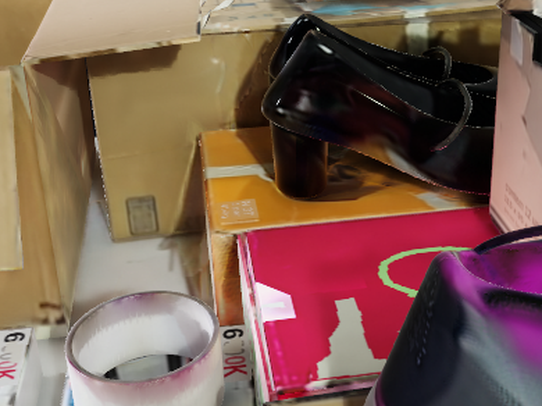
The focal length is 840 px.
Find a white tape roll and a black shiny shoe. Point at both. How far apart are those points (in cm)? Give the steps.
White tape roll: pixel (121, 334), depth ≈ 48.2 cm
Black shiny shoe: pixel (437, 143), depth ≈ 53.0 cm
Offset in the image plane ≈ 21.5 cm
Depth offset = 53.0 - 48.2 = 4.8 cm
Distance = √(offset in the image plane² + depth offset²) = √(21.5² + 4.8²) = 22.0 cm
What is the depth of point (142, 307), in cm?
48.2
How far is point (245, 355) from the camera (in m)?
0.498
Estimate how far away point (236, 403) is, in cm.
46.1
